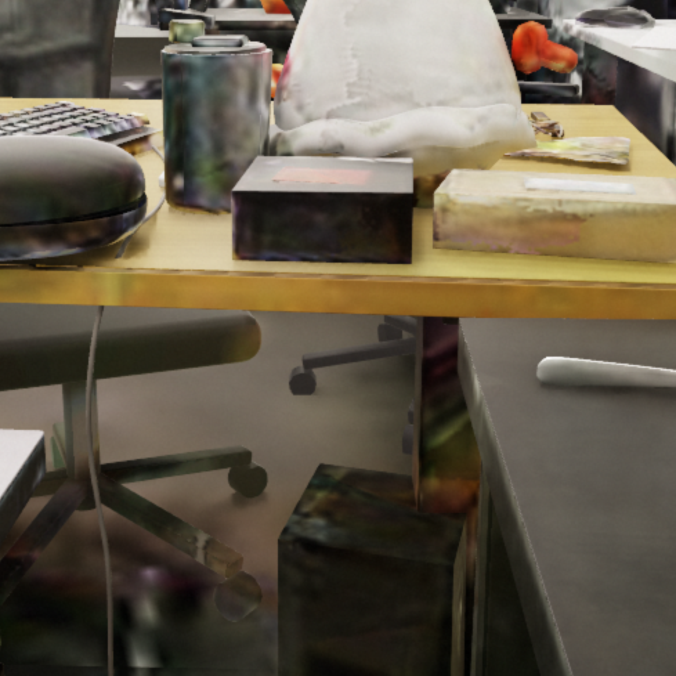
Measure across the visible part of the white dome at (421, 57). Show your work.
Real size ≈ 17.9 cm
Opposite edges: (302, 11), (521, 96)
Apparent size = sqrt((521 - 302)^2 + (96 - 11)^2) = 235 px
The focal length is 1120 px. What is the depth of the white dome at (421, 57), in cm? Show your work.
Depth = focal length * real size / apparent size = 1120 * 17.9 / 235 = 85.3 cm
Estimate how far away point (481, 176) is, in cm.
79.1
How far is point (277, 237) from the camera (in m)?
0.718
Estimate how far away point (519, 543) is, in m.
0.448
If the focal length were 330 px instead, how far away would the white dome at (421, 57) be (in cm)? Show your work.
Depth = focal length * real size / apparent size = 330 * 17.9 / 235 = 25.1 cm
